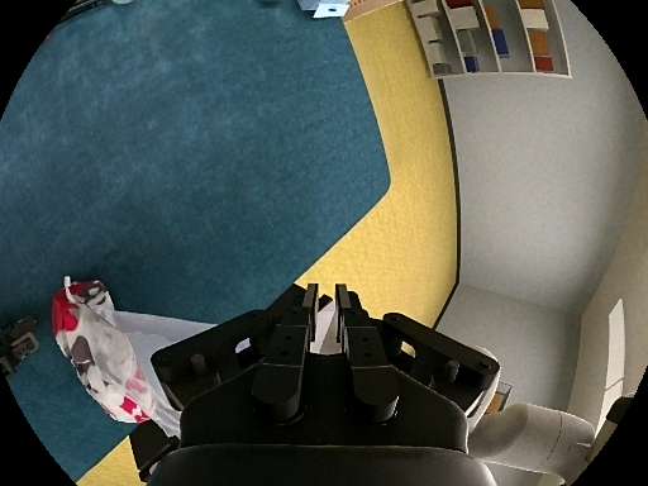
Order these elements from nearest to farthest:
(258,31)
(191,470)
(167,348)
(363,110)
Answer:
(191,470) → (167,348) → (258,31) → (363,110)

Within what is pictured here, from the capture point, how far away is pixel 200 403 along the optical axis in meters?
0.05

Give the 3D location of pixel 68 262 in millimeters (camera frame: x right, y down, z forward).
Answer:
(-337, 26, 184)

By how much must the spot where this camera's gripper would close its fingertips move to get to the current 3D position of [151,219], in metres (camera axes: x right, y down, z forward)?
(-0.239, -0.069, 0.118)

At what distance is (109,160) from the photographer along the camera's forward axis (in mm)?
206

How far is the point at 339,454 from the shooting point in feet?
0.07

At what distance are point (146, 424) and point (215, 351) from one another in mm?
618

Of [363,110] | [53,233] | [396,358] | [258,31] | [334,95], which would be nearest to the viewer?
[396,358]

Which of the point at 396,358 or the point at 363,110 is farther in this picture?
the point at 363,110

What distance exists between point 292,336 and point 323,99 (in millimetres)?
477

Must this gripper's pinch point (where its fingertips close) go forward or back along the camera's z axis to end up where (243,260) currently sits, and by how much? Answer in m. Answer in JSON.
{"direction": "forward", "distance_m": 0.235}

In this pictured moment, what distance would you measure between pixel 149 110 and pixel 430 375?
0.39m

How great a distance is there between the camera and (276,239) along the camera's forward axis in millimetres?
422

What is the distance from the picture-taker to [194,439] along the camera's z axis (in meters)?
0.04

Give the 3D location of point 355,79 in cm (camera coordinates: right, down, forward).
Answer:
(7.4, -39.3, 47.5)

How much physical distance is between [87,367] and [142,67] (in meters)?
0.38

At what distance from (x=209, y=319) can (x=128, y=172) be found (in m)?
0.26

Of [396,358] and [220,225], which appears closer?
[396,358]

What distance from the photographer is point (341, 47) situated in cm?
42.4

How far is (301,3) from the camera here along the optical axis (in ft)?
1.01

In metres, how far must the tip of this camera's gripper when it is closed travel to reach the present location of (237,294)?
0.28

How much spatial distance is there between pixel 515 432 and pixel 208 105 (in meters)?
0.66

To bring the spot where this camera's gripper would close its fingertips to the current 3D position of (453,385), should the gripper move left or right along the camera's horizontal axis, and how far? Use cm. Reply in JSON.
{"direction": "right", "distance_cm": 4.5}

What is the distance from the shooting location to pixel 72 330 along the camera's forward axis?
0.12 m

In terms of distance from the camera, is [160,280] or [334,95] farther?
[334,95]

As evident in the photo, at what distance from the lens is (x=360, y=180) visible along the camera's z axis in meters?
0.55

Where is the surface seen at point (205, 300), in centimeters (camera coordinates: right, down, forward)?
(-19.1, 9.3, 34.5)
